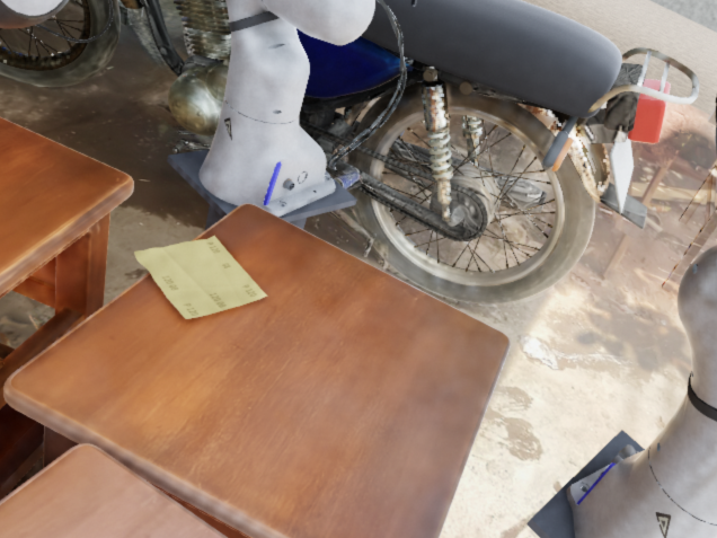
camera to the yellow sandpaper sheet seen at (206, 289) distance pls
Give it in millimetres. -> 783 millimetres
camera to the blue motorcycle seen at (530, 89) distance pls
Give it in millimetres. -> 1180 millimetres
camera to the spot at (381, 191) distance pls
Give it in millimetres. -> 1495 millimetres
camera to the spot at (416, 529) distance pls
Give it in millimetres. -> 615 millimetres
camera to the spot at (138, 535) distance pls
Give it in millimetres. -> 554 millimetres
